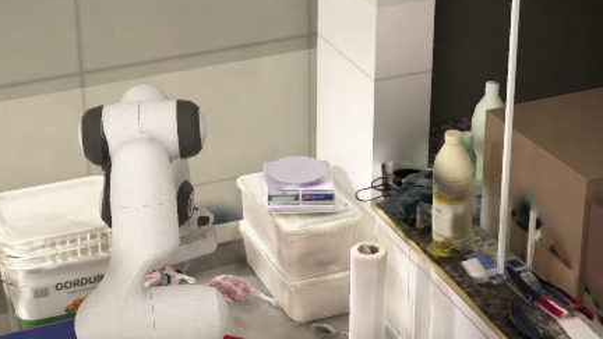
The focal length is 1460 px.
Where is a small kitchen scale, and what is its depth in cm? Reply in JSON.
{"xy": [296, 190], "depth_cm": 325.8}
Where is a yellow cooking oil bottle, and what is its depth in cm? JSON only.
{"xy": [452, 207], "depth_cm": 297.7}
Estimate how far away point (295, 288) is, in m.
3.208
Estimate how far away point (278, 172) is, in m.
3.317
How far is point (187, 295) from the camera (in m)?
2.412
